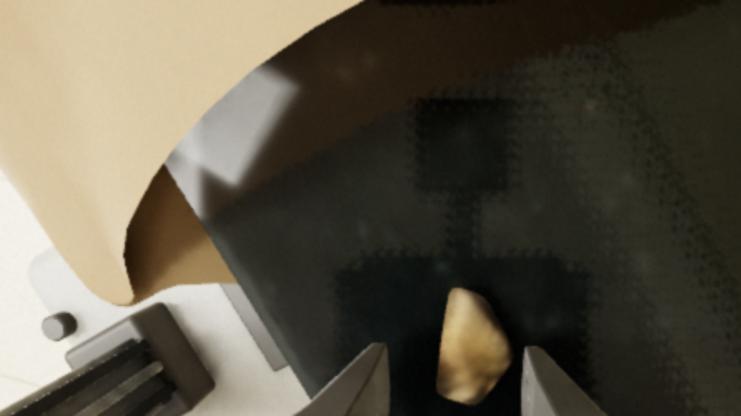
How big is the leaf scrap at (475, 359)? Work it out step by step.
Physical size ≈ 2.4 cm
Endpoints: (469, 404), (484, 299)
Size in the image = √((484 - 469)² + (404 - 299)²) = 106 px
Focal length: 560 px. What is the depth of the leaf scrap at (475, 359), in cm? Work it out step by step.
Depth = focal length × physical size / size in the image = 560 × 2.4 / 106 = 12.7 cm
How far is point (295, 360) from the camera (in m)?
0.128
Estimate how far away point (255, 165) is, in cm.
12.1
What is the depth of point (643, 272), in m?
0.119
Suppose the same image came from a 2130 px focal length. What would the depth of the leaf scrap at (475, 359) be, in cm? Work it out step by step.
Depth = focal length × physical size / size in the image = 2130 × 2.4 / 106 = 48.2 cm
